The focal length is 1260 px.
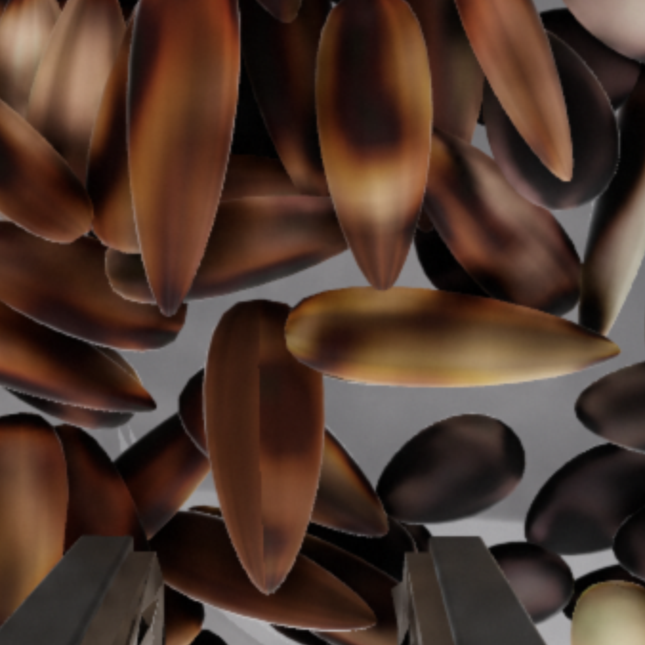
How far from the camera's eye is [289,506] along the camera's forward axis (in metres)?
0.11

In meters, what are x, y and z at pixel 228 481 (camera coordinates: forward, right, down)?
(0.107, -0.008, 0.013)

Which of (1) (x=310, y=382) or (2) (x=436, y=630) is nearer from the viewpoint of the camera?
(2) (x=436, y=630)

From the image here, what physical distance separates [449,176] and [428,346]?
0.01 m

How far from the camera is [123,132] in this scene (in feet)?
0.29

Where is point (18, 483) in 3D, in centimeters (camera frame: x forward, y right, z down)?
(10.7, -2.6, 1.3)

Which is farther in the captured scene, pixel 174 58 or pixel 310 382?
pixel 310 382

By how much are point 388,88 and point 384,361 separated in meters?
0.02

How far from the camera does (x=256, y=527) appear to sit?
0.11 meters

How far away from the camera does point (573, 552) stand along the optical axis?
0.388 ft

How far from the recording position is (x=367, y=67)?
86 millimetres

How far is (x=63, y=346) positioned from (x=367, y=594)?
1.40 inches

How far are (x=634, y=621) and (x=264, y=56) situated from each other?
0.205ft

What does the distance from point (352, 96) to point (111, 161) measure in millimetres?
18

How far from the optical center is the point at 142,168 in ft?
0.28

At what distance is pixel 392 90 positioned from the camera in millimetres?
87

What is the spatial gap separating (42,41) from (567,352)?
0.05 metres

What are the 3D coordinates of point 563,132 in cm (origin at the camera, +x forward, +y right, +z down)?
(9.1, 1.8, -1.4)

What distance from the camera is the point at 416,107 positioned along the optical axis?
0.291ft

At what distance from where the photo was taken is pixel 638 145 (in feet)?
0.32
